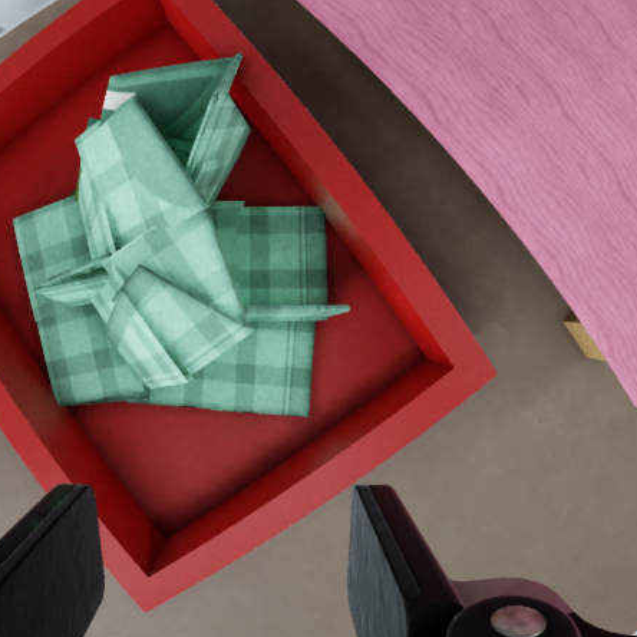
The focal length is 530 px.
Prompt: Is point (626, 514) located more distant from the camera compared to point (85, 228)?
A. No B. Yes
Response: B.

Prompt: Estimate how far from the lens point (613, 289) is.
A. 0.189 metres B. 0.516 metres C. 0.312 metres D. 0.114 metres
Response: C.

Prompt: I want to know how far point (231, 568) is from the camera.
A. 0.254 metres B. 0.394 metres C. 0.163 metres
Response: B.

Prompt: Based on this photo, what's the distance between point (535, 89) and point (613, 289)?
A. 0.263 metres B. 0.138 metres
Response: B.

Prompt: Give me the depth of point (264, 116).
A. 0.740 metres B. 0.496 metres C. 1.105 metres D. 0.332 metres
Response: D.

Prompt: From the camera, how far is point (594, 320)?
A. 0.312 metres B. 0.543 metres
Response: A.

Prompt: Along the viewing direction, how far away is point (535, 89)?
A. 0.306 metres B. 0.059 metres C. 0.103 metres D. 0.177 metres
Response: A.

